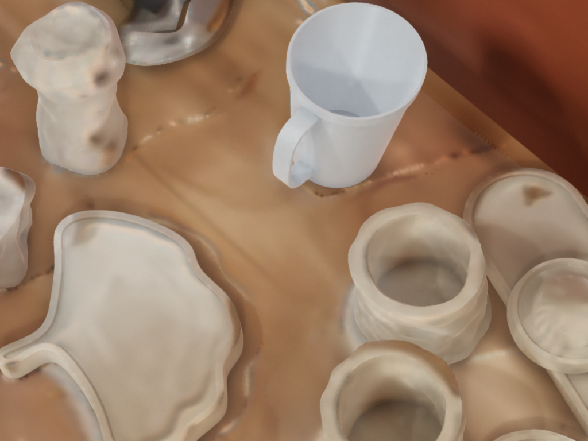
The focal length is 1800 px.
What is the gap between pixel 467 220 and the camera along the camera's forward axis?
1113 millimetres

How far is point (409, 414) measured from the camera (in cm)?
105.3

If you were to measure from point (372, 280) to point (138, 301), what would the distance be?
0.15 meters

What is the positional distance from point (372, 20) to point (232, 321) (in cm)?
20.6

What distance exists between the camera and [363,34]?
112.3 cm

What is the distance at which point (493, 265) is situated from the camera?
1096mm

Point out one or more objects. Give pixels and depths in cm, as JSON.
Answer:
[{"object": "off-white hourglass-shaped vase", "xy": [58, 65], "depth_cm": 106.6}, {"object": "off-white fan-shaped dish", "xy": [135, 301], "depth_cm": 108.9}, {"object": "off-white jar", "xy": [423, 250], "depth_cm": 109.4}, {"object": "white plastic mug", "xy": [360, 72], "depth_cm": 114.4}]

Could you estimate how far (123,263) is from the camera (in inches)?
43.42

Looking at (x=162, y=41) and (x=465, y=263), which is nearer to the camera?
(x=465, y=263)

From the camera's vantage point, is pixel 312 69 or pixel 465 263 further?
pixel 312 69

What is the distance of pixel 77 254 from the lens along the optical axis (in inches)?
43.60

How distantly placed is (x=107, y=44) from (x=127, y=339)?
17.6cm

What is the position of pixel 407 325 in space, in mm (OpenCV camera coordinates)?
(65, 60, 1028)

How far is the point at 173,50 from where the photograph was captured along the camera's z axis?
118.9 centimetres

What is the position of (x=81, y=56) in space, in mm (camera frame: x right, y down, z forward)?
(-126, -97, 1066)

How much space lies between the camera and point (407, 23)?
1.10 m

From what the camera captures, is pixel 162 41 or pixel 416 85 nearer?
pixel 416 85

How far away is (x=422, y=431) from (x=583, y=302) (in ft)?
0.40
